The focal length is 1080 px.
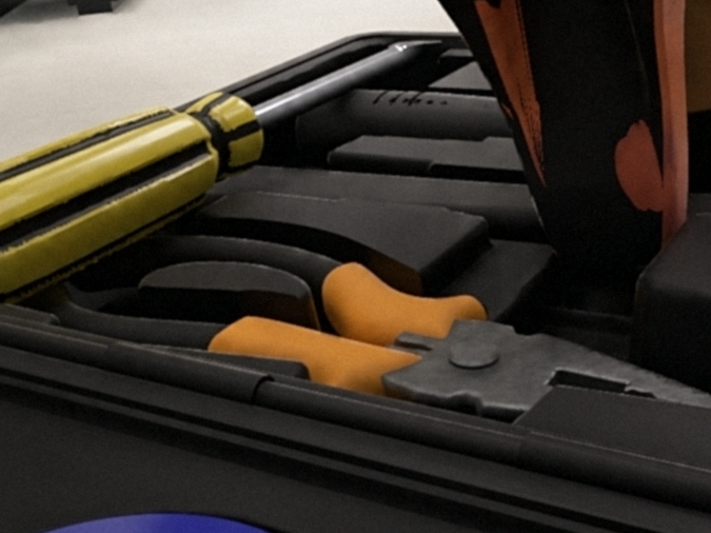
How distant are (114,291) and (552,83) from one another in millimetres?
108

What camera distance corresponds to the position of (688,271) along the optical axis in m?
0.166

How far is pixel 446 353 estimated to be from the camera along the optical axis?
0.548ft

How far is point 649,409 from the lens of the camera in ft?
0.428

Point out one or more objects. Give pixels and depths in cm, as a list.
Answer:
- large screwdriver (16, 225): 18.8 cm

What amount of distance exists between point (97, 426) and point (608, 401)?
0.066 meters

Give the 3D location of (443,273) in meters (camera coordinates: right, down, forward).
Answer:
(0.016, 0.001, 0.195)

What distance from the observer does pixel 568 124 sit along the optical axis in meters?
0.188

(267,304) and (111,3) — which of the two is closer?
(267,304)

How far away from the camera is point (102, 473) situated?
132 mm

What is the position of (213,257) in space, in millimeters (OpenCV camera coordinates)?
(-28, -2, 217)

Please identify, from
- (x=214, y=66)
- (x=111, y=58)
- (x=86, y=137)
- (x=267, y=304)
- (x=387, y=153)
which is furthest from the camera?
(x=111, y=58)

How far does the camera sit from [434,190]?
232 mm

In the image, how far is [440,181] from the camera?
0.775 ft

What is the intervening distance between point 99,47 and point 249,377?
43.5 cm

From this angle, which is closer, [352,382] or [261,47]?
[352,382]

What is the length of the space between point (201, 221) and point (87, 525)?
0.380ft

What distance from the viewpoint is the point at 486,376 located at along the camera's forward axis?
15.9 centimetres
